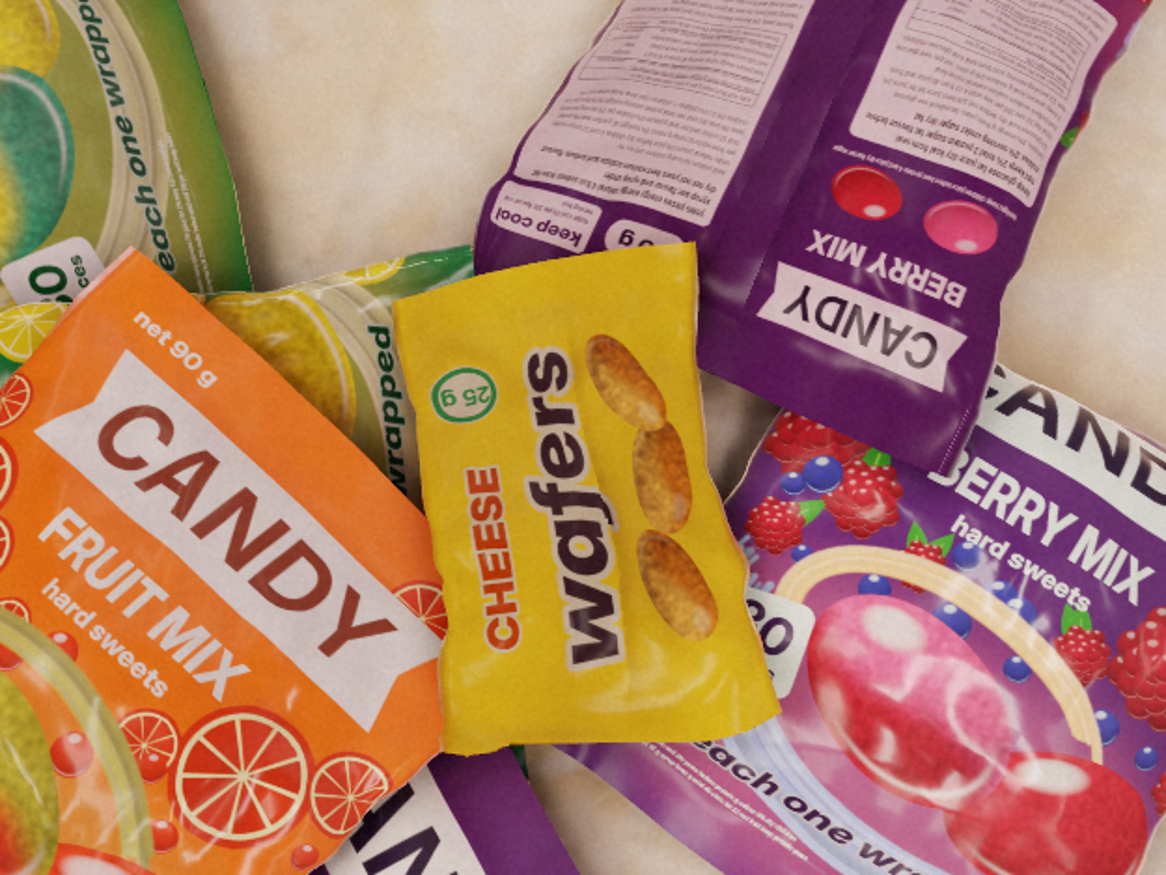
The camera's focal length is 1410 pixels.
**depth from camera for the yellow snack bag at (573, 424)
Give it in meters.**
0.31

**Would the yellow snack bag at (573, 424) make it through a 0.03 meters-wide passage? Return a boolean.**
false

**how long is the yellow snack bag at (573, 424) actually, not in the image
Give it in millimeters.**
111

